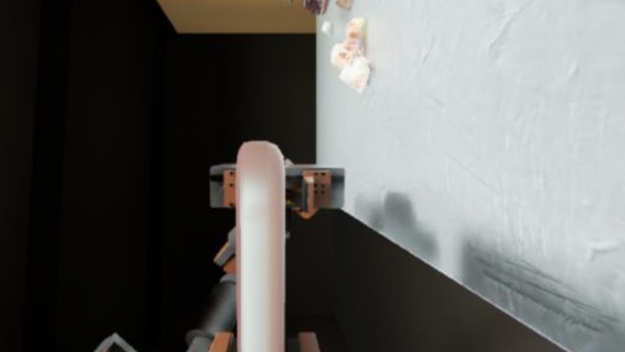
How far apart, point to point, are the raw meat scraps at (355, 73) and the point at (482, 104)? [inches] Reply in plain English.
About 14.1 inches, straight-line.

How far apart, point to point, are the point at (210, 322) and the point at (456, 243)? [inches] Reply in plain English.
About 18.7 inches, straight-line.

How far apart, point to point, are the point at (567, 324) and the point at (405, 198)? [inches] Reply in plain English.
About 9.4 inches, straight-line.

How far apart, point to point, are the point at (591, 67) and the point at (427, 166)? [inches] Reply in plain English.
About 7.4 inches, straight-line.

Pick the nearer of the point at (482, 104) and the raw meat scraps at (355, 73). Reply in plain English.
The point at (482, 104), by the look of it.

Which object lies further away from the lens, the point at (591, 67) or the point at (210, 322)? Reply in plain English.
That would be the point at (210, 322).

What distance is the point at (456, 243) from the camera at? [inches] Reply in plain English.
About 11.6 inches.

